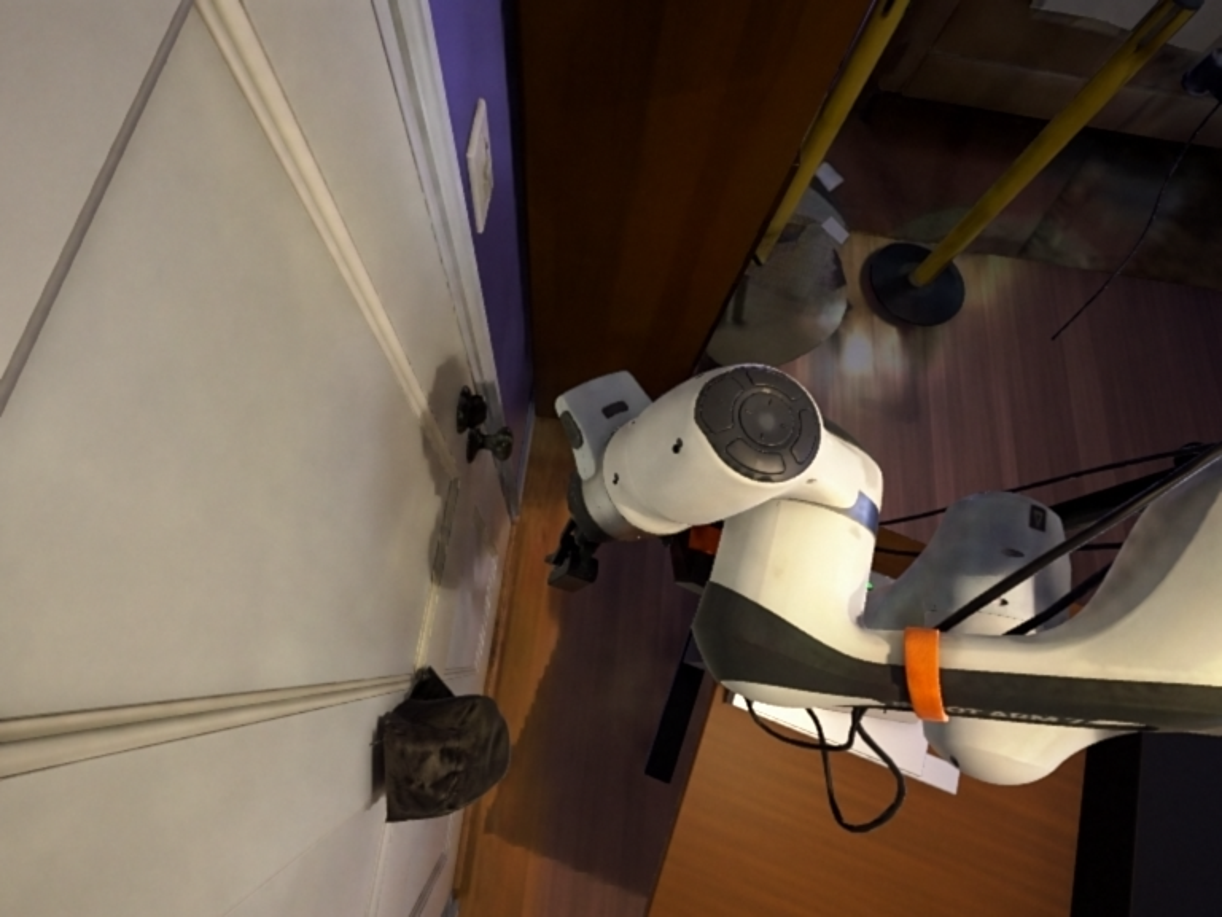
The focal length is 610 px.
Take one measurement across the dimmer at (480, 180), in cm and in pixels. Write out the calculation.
True span ≈ 12.4 cm
Edge pixels: (475, 117), (484, 224)
Span in pixels = √((484 - 475)² + (224 - 117)²) = 107 px
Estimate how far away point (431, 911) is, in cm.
116.1
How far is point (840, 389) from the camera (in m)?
2.024
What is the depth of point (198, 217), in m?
0.248
